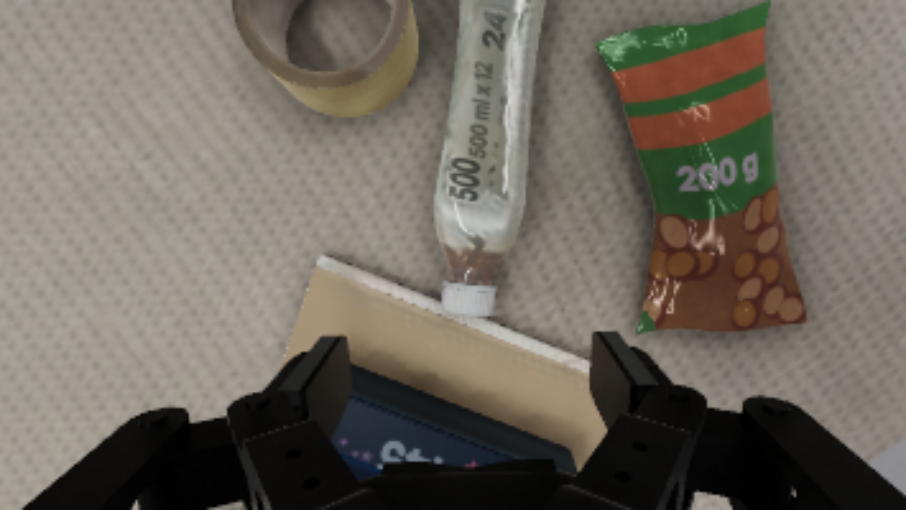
To center on the clear plastic bottle located at (x=491, y=161), the arm must translate right.
In the pointing direction, the distance still to close between the jaws and the clear plastic bottle located at (x=491, y=161) is 12.2 centimeters.
For the fingertips to be even with the spot at (x=511, y=332), the arm must advance 13.7 centimeters.
Laterally, the spot at (x=368, y=465) lies away from the gripper tips by 5.5 centimeters left.
Centering the claw on the spot at (x=636, y=67) means moving it 9.9 centimeters right and 10.9 centimeters up.
